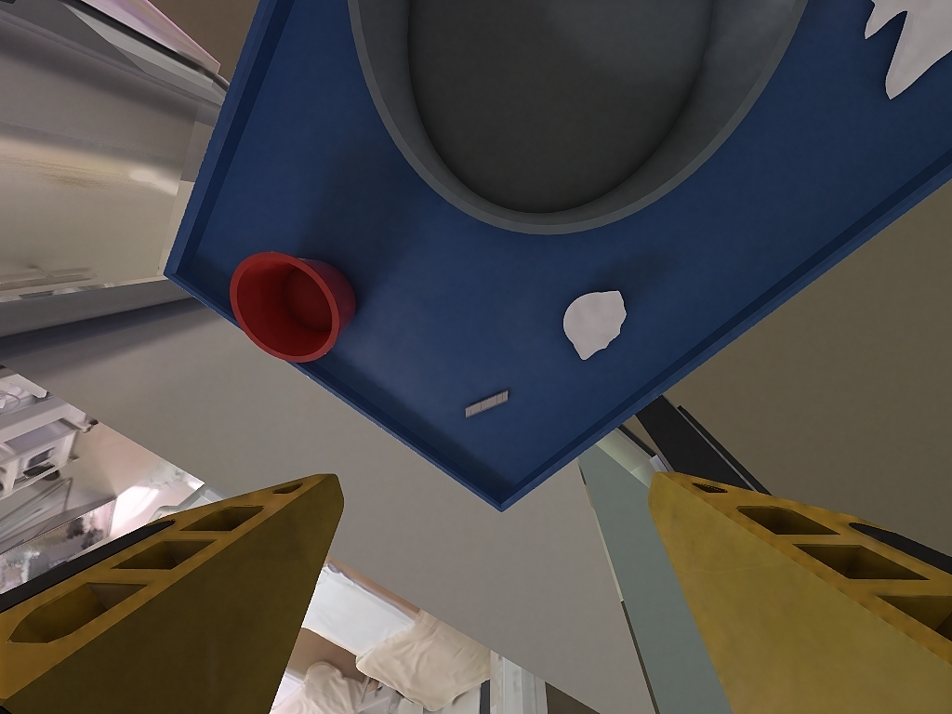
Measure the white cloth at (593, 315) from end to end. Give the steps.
Physical size ≈ 3.5 cm
Edge pixels: (582, 295), (609, 342)
Size in pixels = √((609 - 582)² + (342 - 295)²) = 54 px
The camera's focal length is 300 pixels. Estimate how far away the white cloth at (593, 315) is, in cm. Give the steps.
Depth = focal length × physical size / size in pixels = 300 × 3.5 / 54 = 19.4 cm
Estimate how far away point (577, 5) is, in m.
0.15
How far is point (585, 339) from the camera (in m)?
0.20
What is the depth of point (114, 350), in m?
0.40
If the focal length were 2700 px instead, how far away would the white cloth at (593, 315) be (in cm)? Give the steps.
Depth = focal length × physical size / size in pixels = 2700 × 3.5 / 54 = 175.0 cm
